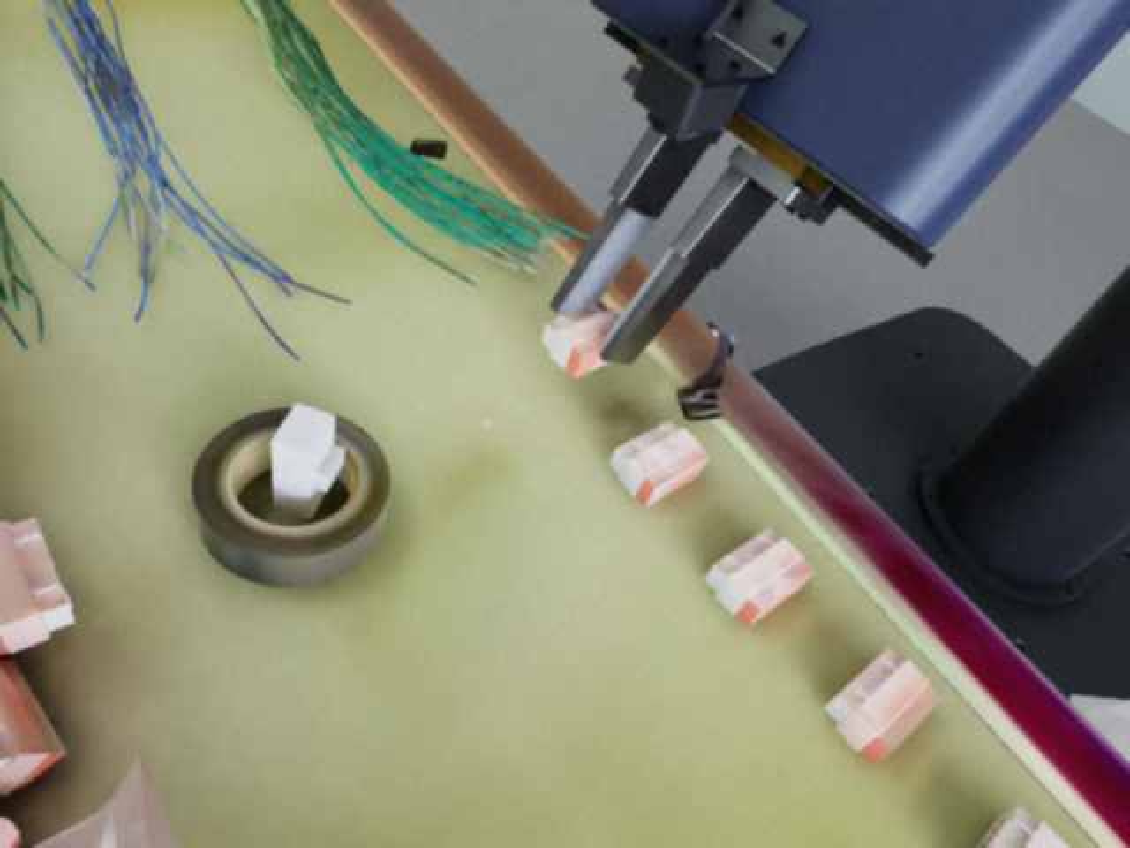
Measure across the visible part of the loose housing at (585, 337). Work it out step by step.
Physical size ≈ 2.5 cm
Endpoints: (574, 311), (599, 367)
Apparent size = sqrt((599 - 574)^2 + (367 - 311)^2) = 61 px
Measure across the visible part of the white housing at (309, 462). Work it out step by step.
Physical size ≈ 2.2 cm
Endpoints: (272, 450), (338, 472)
Apparent size = sqrt((338 - 272)^2 + (472 - 450)^2) = 70 px
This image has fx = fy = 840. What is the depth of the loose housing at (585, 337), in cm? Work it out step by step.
Distance = focal length * physical size / apparent size = 840 * 2.5 / 61 = 34.4 cm
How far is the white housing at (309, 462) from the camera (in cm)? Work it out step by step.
Distance = focal length * physical size / apparent size = 840 * 2.2 / 70 = 26.4 cm
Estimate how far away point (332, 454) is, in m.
0.264
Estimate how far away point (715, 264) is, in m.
0.310
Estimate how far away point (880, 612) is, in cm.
30.0
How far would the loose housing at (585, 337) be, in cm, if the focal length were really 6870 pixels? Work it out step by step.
Distance = focal length * physical size / apparent size = 6870 * 2.5 / 61 = 281.6 cm
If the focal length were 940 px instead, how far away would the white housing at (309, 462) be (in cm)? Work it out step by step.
Distance = focal length * physical size / apparent size = 940 * 2.2 / 70 = 29.5 cm
